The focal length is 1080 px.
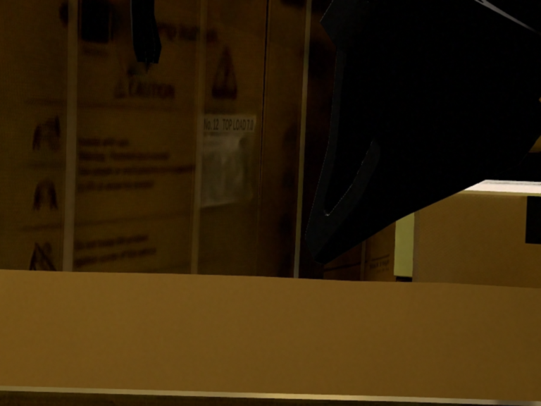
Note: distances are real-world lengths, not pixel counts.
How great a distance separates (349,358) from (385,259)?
135.1cm

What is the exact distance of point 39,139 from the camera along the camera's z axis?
3.811 feet

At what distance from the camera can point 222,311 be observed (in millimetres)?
752

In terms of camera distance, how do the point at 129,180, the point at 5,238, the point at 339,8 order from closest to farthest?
1. the point at 339,8
2. the point at 5,238
3. the point at 129,180

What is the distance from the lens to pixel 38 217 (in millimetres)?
1170

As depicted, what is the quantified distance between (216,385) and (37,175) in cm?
50.1

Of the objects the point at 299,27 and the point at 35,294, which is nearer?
the point at 35,294

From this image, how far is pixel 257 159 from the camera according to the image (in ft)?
5.228

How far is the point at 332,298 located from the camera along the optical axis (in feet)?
2.470

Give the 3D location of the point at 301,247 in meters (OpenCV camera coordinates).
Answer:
(0.051, 0.072, 1.749)

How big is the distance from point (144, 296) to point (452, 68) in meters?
0.496

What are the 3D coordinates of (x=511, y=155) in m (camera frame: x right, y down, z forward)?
(0.069, -0.014, 0.307)

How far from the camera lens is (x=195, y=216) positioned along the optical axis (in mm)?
1453

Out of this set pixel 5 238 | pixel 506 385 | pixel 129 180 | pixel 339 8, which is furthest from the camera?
pixel 129 180

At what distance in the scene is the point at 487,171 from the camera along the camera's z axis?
0.312 meters

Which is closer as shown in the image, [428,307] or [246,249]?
[428,307]

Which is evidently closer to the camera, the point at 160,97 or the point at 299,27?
the point at 160,97

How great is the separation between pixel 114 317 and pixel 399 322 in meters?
0.199

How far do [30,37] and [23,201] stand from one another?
0.175m

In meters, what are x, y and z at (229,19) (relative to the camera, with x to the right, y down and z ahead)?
(-0.056, -0.254, 1.491)

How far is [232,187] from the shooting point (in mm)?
1537

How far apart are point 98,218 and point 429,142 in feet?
3.258

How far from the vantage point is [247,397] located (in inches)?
16.50
